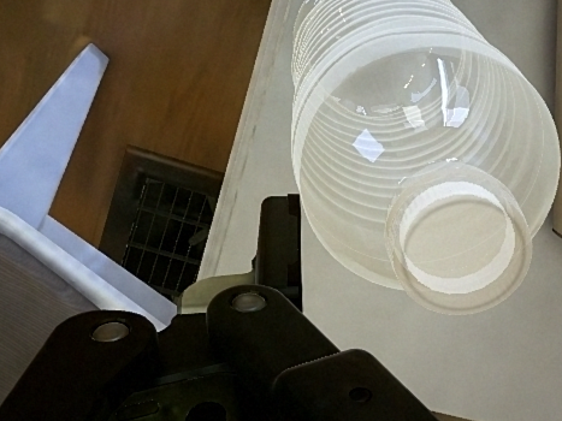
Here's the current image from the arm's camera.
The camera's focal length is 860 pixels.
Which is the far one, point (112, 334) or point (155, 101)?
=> Point (155, 101).
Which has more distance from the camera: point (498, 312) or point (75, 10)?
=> Point (75, 10).
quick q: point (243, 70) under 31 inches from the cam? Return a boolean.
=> False
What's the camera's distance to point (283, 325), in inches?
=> 4.4 inches.
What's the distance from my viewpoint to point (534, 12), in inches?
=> 13.3 inches.
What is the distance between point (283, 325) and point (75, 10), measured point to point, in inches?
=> 36.1 inches.
